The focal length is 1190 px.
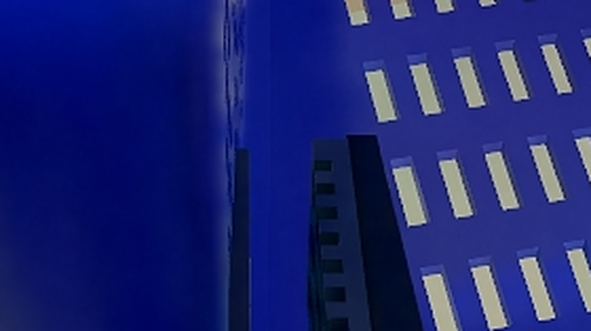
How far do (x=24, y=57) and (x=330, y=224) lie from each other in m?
0.060

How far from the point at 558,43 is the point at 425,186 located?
36 millimetres

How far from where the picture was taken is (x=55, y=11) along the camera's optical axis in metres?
0.064

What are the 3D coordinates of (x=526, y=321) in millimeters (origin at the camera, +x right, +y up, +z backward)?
(33, -22, -175)

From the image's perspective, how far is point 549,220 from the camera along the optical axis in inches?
7.18

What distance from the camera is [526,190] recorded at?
18.4 centimetres

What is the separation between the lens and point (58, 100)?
70 millimetres

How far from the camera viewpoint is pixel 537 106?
0.626ft

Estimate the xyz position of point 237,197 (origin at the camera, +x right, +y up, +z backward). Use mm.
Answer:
(-6, -3, -126)

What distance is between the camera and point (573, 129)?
0.190 m

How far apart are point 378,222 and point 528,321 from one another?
0.199 ft

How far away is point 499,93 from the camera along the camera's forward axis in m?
0.191

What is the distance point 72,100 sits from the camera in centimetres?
7.0

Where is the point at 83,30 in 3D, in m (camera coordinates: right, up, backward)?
(-0.012, 0.008, -0.066)

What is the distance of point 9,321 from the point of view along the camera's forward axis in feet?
0.287

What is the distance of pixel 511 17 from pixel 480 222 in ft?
0.124
